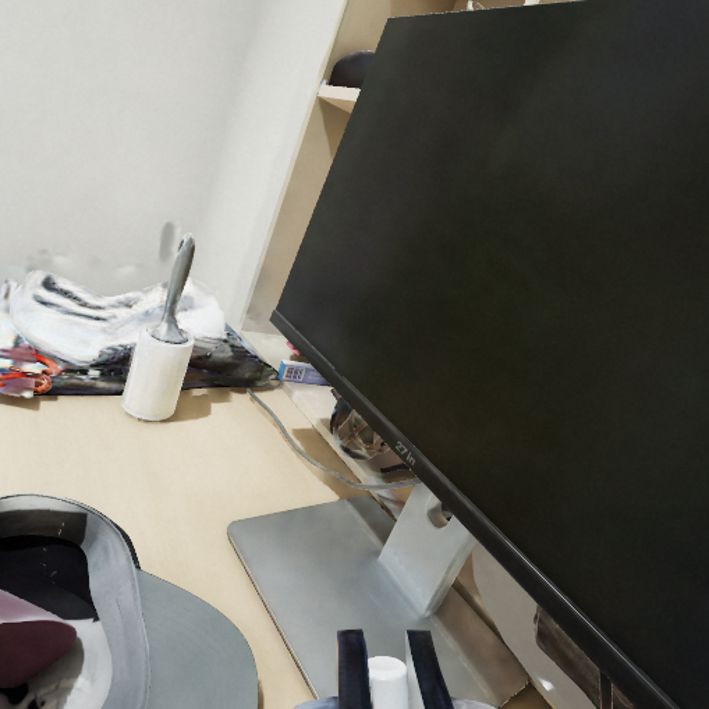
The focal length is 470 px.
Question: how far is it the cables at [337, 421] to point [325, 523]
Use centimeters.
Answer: 18.1

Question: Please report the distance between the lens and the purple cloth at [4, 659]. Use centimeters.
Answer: 26.2

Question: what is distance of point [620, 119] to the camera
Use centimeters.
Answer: 28.7

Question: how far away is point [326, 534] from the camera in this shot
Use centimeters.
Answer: 51.2

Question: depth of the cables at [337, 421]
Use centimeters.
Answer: 68.5

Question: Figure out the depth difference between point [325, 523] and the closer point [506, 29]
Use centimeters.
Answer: 17.0

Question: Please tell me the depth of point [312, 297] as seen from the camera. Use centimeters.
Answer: 51.0

